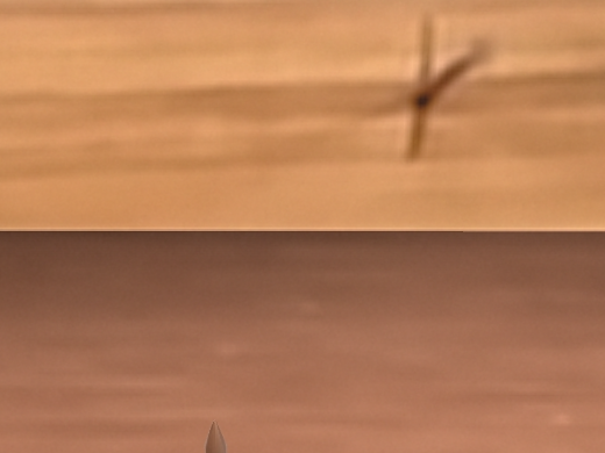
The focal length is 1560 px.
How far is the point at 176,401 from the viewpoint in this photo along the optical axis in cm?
17.0

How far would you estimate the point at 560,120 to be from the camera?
0.13 meters

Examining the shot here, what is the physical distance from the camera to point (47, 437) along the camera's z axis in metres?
0.17

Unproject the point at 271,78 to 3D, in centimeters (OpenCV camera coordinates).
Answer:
(-0.3, -1.2, 12.9)

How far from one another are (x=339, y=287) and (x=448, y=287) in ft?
0.04

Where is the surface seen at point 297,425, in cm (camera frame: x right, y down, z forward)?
(-0.1, 2.2, 17.2)

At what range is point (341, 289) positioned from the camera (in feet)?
0.53

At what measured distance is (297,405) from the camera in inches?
6.70

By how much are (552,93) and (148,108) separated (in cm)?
3.4

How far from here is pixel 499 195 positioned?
5.39 inches

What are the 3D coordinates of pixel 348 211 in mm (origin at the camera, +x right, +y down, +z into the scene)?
(4, -1, 138)

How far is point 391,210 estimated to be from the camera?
138 mm

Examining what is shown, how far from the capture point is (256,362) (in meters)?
0.17

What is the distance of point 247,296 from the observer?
16.1cm
